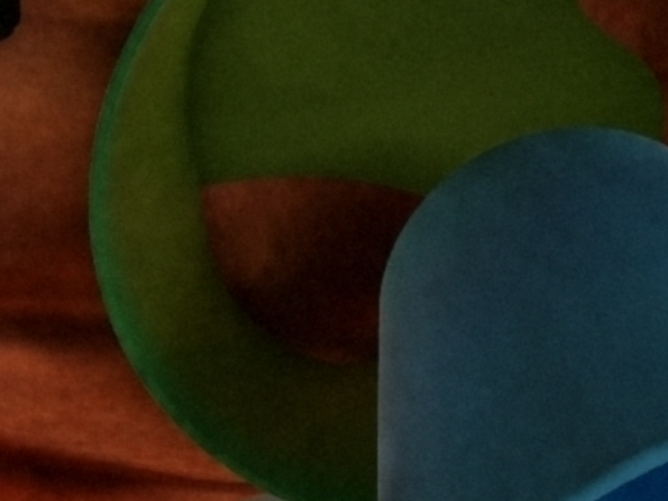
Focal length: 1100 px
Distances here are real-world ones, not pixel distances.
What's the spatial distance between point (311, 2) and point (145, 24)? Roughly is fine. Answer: 5 centimeters
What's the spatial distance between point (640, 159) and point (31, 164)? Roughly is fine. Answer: 11 centimeters
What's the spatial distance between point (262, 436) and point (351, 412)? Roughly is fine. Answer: 2 centimeters
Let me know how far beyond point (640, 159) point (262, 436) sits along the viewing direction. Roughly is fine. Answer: 5 centimeters
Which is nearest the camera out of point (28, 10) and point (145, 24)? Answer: point (145, 24)
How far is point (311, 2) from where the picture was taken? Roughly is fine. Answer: 18 centimeters
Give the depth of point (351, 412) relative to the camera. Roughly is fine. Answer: 20 centimeters
